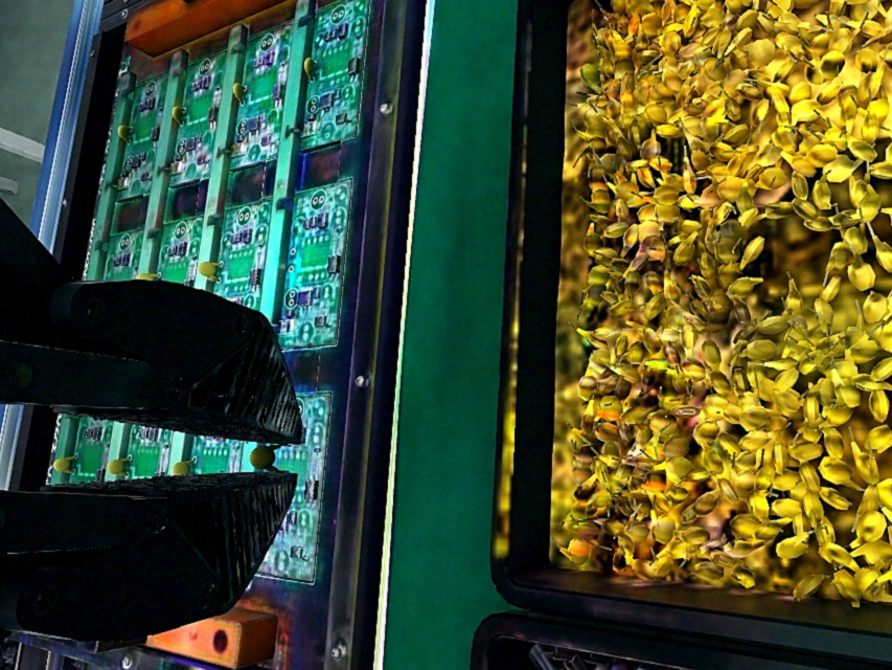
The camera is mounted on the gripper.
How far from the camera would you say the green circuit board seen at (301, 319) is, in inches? Around 10.5 in.
